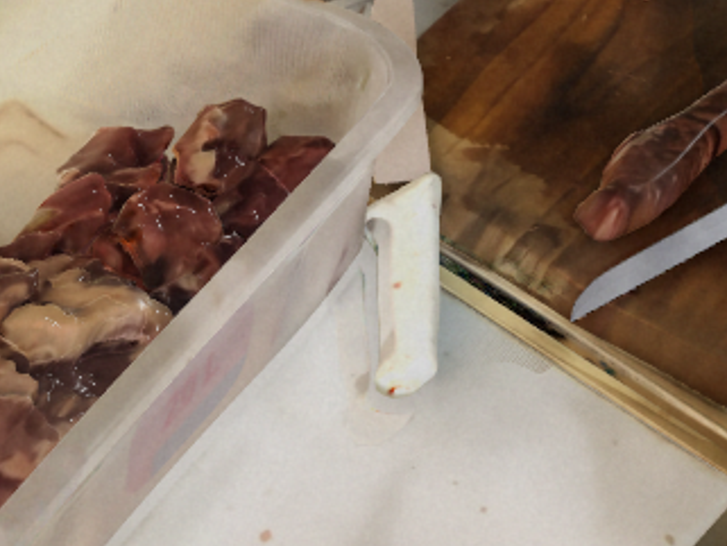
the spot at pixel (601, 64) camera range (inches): 50.5
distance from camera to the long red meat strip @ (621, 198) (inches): 46.4
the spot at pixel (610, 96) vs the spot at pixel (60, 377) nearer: spot at pixel (60, 377)
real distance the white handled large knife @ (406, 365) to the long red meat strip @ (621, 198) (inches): 6.7
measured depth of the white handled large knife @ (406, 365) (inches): 43.7
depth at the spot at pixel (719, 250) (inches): 46.6
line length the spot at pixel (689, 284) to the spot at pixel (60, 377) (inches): 14.0
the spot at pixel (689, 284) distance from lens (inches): 45.9
